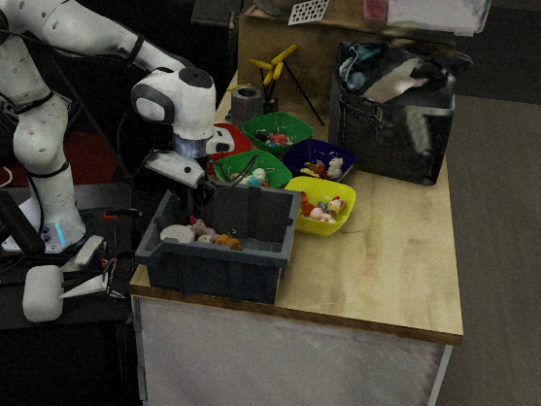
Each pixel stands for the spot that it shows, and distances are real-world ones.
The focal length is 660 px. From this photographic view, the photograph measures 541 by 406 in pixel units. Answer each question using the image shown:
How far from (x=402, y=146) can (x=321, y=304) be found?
61.3 centimetres

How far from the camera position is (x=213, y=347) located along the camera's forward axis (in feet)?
5.716

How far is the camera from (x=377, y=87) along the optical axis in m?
1.931

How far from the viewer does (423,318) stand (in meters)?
1.585

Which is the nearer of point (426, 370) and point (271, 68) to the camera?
point (426, 370)

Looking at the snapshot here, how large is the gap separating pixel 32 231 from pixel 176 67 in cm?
45.9

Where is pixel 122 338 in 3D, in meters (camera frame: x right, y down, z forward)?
(-0.555, 0.510, 2.500)

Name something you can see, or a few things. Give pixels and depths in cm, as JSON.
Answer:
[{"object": "dark teal cloth", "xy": [372, 50], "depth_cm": 202.6}]

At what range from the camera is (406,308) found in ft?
5.280

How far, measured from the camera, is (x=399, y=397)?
68.40 inches

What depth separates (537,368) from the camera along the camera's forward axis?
262.3 centimetres

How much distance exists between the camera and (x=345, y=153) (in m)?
2.046

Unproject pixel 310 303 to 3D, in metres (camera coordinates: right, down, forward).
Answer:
(0.097, 0.244, 1.606)

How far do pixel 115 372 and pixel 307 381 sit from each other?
0.761m

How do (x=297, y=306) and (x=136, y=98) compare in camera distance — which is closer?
(x=136, y=98)

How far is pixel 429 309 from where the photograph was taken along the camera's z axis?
161.1cm

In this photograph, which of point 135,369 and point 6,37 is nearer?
point 6,37

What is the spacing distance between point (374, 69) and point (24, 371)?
5.515ft
